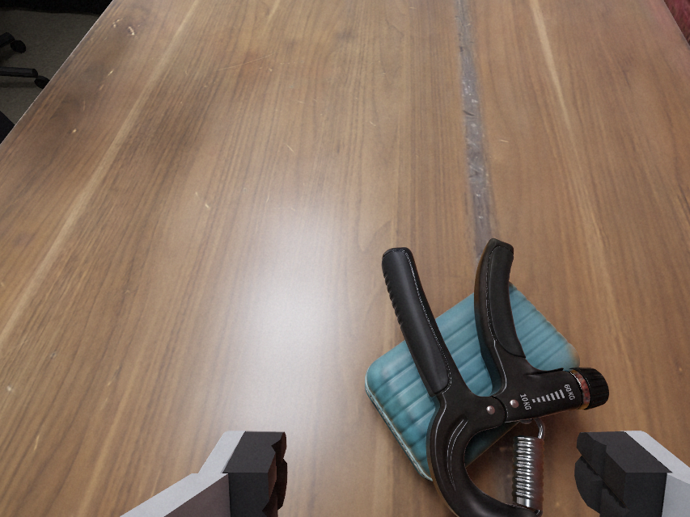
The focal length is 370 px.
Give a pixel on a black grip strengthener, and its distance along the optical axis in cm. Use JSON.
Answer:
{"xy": [583, 388], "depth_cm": 18.5}

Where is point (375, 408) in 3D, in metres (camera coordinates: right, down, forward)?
(0.021, 0.101, 0.250)

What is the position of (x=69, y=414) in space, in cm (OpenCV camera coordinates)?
(-18.3, 10.4, 25.9)

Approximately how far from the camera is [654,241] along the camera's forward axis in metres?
0.302

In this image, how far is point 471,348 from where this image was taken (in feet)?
0.715

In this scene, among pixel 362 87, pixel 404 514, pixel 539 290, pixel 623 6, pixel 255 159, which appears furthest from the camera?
pixel 623 6

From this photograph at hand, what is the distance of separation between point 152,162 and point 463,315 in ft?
1.045

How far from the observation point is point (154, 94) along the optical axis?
1.366ft

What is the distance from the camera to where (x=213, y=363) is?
0.270 metres

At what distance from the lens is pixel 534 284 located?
11.35 inches

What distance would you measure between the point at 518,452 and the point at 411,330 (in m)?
0.078

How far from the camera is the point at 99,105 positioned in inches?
16.17

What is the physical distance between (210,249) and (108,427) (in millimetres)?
141

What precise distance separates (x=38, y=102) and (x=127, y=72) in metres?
0.094

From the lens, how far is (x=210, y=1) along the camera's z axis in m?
0.507

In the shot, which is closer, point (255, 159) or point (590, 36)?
point (255, 159)

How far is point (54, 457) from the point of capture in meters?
0.247

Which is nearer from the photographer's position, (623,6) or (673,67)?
(673,67)
